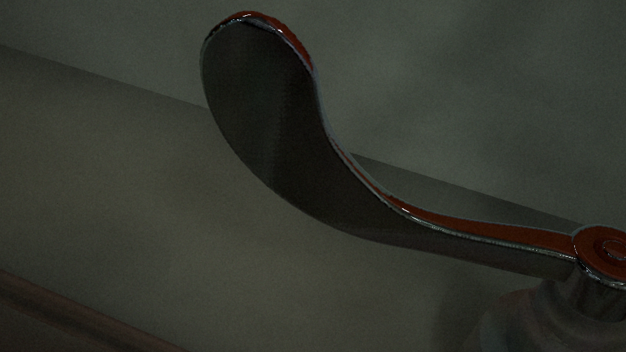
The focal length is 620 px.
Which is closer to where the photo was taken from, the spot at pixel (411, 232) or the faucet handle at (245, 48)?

The faucet handle at (245, 48).

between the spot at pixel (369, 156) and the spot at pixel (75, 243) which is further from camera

The spot at pixel (369, 156).

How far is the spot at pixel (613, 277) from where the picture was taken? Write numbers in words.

One hundred forty millimetres.

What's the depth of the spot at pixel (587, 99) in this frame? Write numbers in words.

Two hundred twenty-three millimetres.

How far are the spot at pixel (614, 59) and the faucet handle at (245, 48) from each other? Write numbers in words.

One hundred forty-two millimetres.

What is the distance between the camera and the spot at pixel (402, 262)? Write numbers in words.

Two hundred thirty millimetres.

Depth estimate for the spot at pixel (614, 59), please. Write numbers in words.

Two hundred twelve millimetres.

